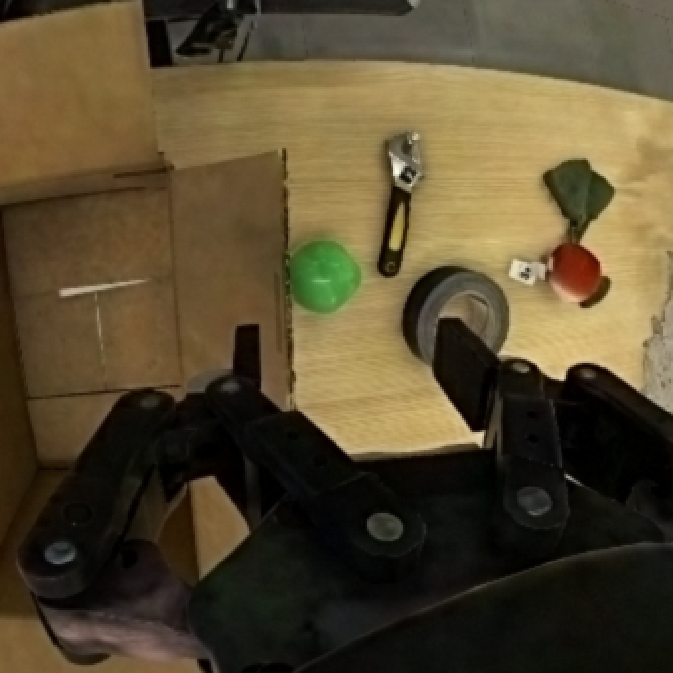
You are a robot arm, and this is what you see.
**Question:** farther from camera: the tape roll at (x=427, y=316) than the spot at (x=490, y=370)? Reply YES or NO.
**Answer:** YES

**Question:** How far is it from the spot at (x=381, y=368) over to the spot at (x=618, y=129) in millimetres?
**Answer:** ~500 millimeters

**Question:** From the camera, how far is the spot at (x=360, y=105) in millimetres?
**Answer:** ~543 millimeters

**Question:** I need to know: is the spot at (x=618, y=129) over 300 millimeters from the camera? Reply YES or NO.
**Answer:** YES

**Question:** Going by depth from the camera, is the spot at (x=46, y=537) the nearer one relative to the spot at (x=381, y=368)? Reply YES or NO.
**Answer:** YES

**Question:** Is the spot at (x=622, y=348) in front of the spot at (x=20, y=553), as seen from the camera? Reply YES or NO.
**Answer:** NO

**Question:** For the log: distance between the spot at (x=622, y=348) and the tape roll at (x=427, y=316) in millimetres?
**Answer:** ~397 millimeters

